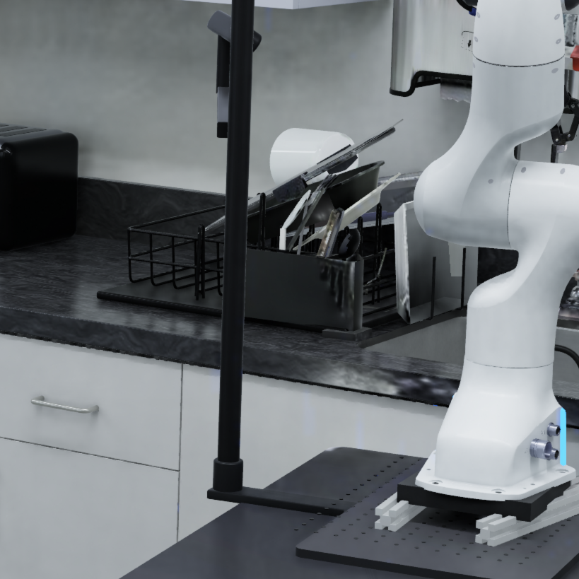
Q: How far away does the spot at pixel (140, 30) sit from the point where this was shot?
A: Roughly 14.8 ft.
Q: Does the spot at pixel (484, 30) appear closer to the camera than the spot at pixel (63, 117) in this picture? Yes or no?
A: Yes.
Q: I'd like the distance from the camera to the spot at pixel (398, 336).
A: Roughly 12.9 ft.
